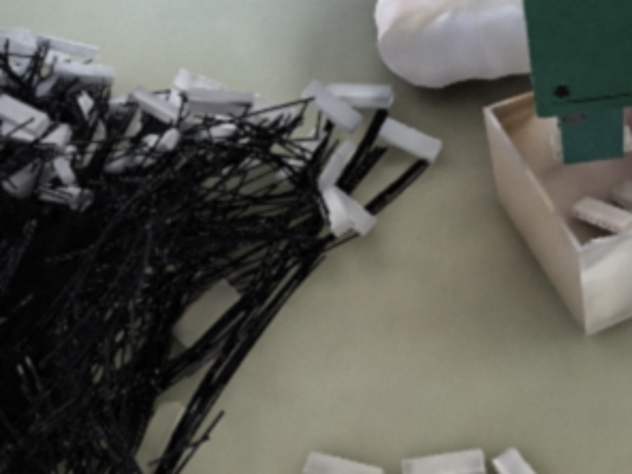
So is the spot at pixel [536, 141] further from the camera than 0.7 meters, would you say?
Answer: Nope
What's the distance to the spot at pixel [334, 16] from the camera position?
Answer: 0.611 meters
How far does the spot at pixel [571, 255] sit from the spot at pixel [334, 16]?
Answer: 0.260 meters
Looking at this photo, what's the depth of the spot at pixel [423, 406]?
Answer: 0.435 meters
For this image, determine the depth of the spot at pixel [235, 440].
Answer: 0.448 meters
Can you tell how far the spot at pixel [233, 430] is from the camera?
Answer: 0.452 meters
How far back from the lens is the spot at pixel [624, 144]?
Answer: 0.428 meters
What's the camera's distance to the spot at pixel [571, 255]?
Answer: 0.407 meters
